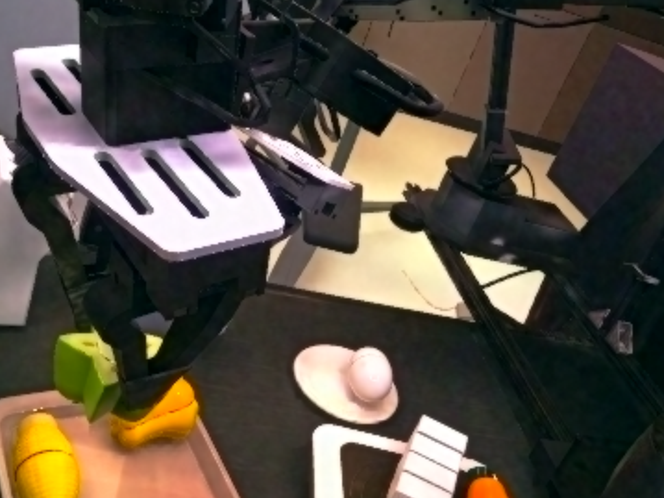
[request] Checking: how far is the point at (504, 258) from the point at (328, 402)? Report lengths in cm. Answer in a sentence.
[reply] The point at (328, 402) lies at a distance from the point at (504, 258) of about 42.9 cm.
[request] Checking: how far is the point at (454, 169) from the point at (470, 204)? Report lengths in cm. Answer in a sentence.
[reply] The point at (470, 204) lies at a distance from the point at (454, 169) of about 5.1 cm.
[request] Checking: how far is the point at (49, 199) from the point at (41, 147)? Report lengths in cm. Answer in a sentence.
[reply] The point at (41, 147) lies at a distance from the point at (49, 199) of about 6.2 cm.
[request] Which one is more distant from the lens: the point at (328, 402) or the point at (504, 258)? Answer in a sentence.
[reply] Between the point at (328, 402) and the point at (504, 258), the more distant from the lens is the point at (504, 258).
